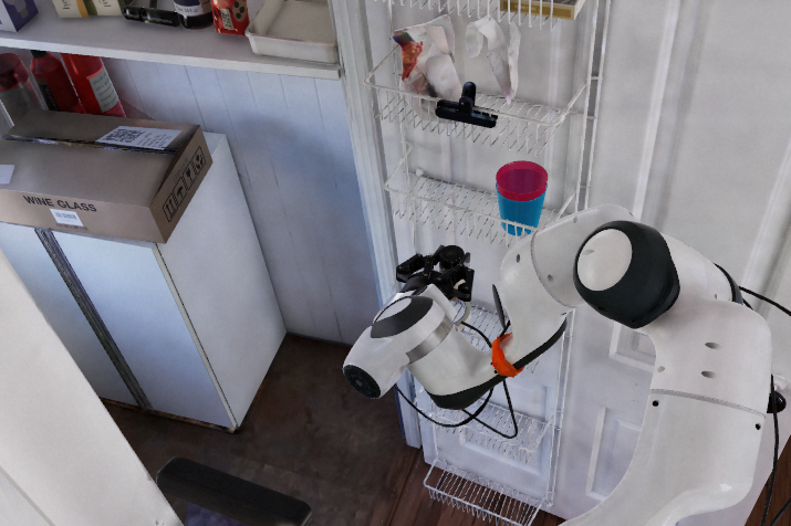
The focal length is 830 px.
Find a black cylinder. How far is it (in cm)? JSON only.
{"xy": [168, 18], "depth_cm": 156.1}
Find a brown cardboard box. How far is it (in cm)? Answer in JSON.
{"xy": [120, 161], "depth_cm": 182.6}
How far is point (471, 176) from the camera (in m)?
1.39
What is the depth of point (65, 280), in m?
2.06
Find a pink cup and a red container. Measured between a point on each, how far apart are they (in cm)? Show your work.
Pink cup: at (530, 185), depth ≈ 129.4 cm
Red container: at (50, 67), depth ≈ 193.2 cm
Gap in the image plane ≈ 105.5 cm
Depth gap = 193.2 − 129.4 = 63.8 cm
Distance = √(gap in the image plane² + depth gap²) = √(105.5² + 63.8²) = 123.3 cm
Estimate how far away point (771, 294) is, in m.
1.26
